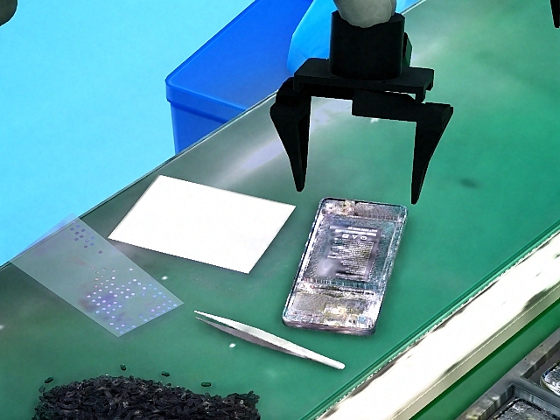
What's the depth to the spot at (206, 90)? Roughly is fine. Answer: 269 centimetres
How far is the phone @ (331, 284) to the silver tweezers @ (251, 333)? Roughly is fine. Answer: 9 centimetres
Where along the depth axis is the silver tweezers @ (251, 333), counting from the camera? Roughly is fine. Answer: 171 centimetres
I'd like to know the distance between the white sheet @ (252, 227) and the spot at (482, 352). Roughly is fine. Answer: 24 centimetres
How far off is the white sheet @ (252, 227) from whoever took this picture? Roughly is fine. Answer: 184 centimetres
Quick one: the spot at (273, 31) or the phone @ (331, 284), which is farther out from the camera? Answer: the spot at (273, 31)
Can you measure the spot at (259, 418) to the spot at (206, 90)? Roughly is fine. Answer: 108 centimetres
